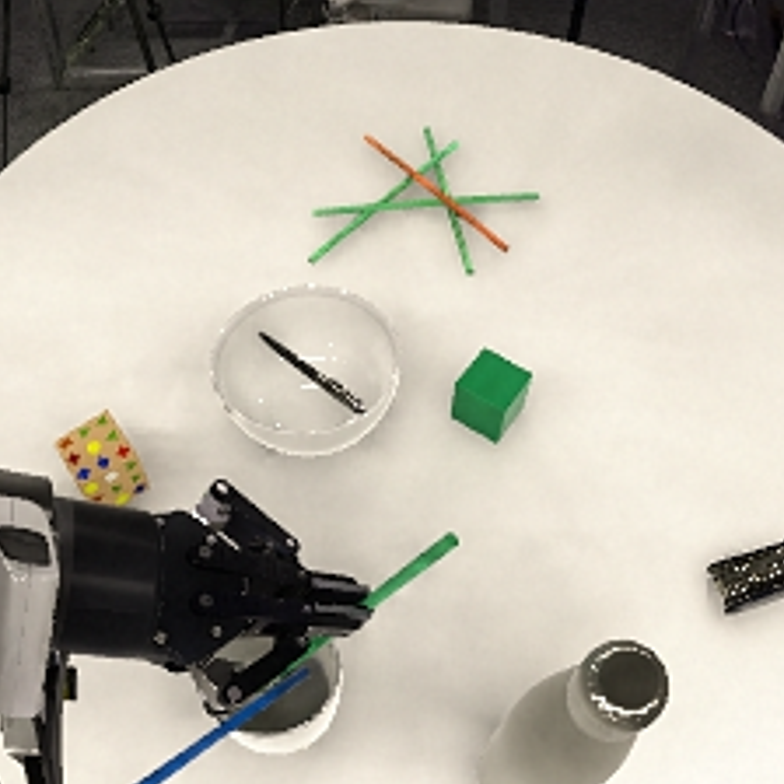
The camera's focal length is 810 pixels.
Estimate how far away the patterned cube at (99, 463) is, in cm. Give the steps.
Real size ~ 5.4 cm
Endpoints: (73, 479), (132, 446)
Apparent size = sqrt((132 - 73)**2 + (479 - 446)**2) = 68 px
Depth = focal length * real size / apparent size = 810 * 5.4 / 68 = 64.3 cm
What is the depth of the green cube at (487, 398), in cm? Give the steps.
Real size ~ 6.9 cm
Endpoints: (469, 429), (510, 360)
Apparent size = sqrt((510 - 469)**2 + (429 - 360)**2) = 80 px
Depth = focal length * real size / apparent size = 810 * 6.9 / 80 = 69.9 cm
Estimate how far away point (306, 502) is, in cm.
65.5
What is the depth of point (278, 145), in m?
0.914
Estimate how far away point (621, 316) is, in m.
0.774
